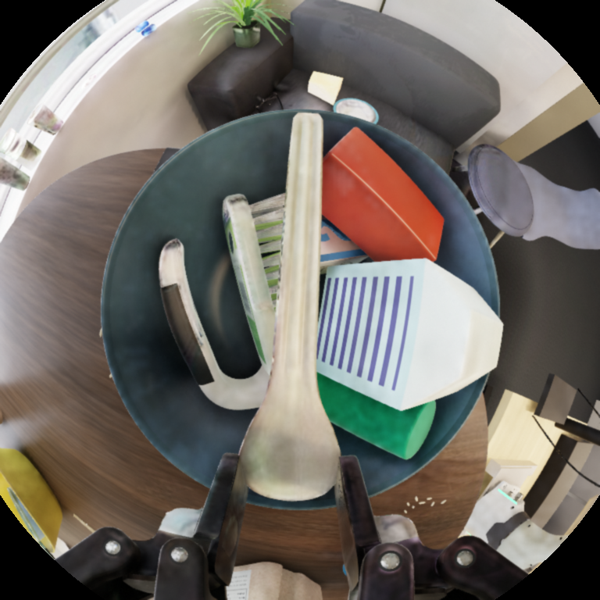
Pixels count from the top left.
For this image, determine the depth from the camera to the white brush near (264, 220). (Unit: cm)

It's about 10.1 cm away.

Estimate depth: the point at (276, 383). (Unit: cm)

It's 7.5 cm away.

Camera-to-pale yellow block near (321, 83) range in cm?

Depth: 79.2 cm.

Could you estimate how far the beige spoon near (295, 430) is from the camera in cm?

Maybe 7.7 cm.

